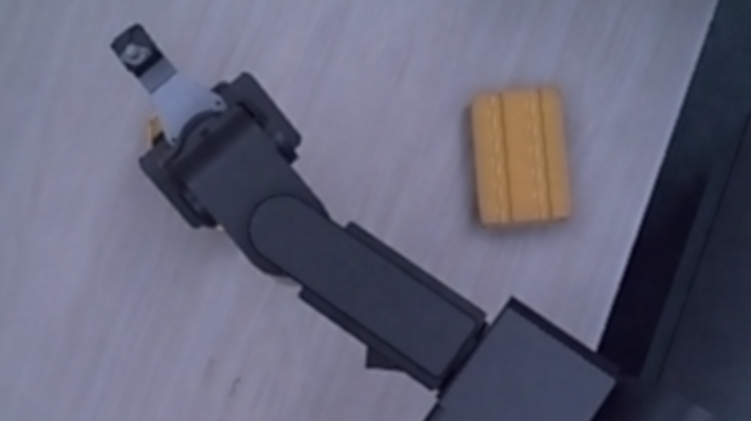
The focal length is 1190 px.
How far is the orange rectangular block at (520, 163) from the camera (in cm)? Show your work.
Real size ≈ 10.9 cm
Edges: (514, 90), (526, 226)
Size in pixels = √((526 - 514)² + (226 - 90)²) = 137 px
Depth = focal length · real size / size in pixels = 1190 · 10.9 / 137 = 94.7 cm
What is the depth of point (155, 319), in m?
0.99
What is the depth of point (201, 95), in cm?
82.4
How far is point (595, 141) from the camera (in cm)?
95.6
